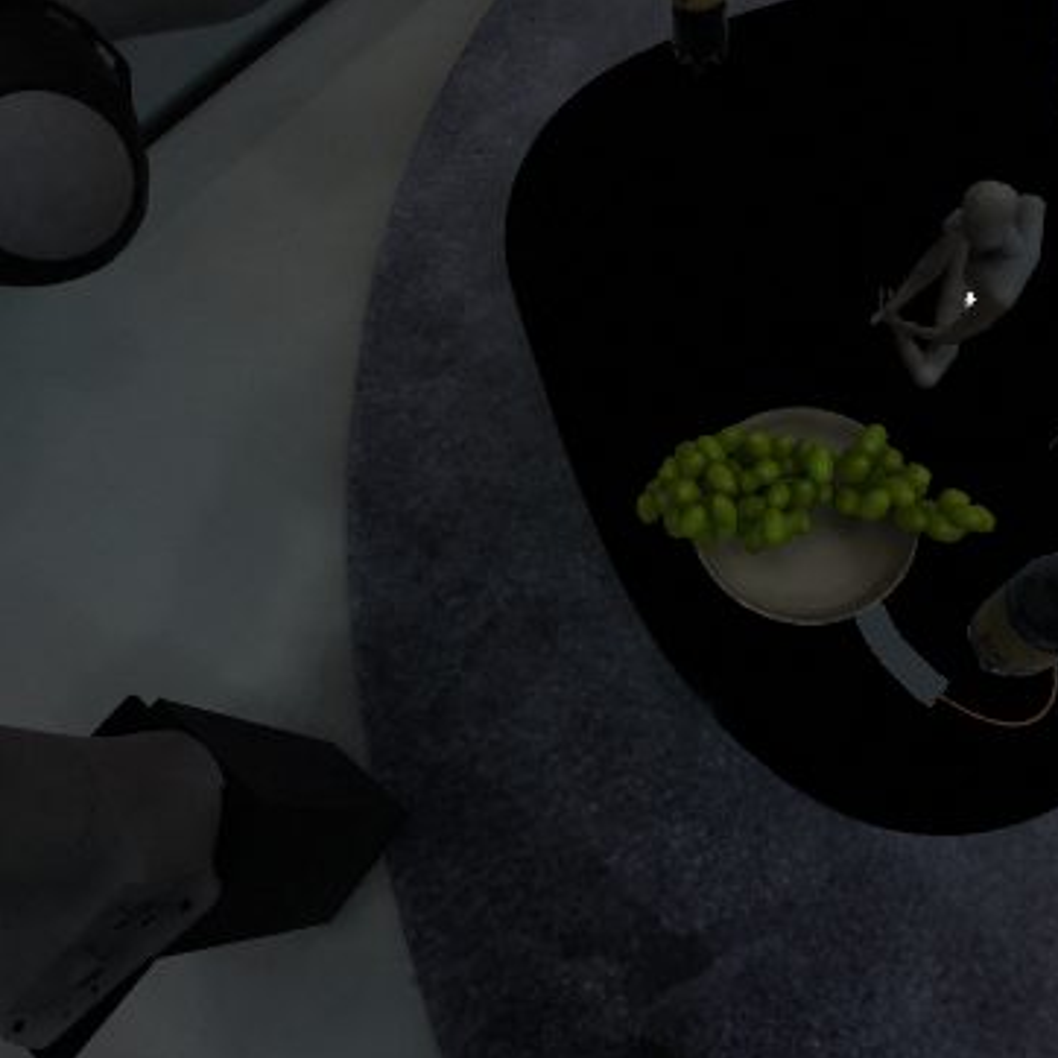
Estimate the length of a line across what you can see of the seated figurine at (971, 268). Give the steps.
Actual size ~ 18.9 cm
Opposite edges: (898, 350), (1037, 196)
Size in pixels = sqrt((1037 - 898)**2 + (350 - 196)**2) = 207 px
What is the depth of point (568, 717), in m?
1.068
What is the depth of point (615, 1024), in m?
0.923
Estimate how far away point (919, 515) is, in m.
0.678
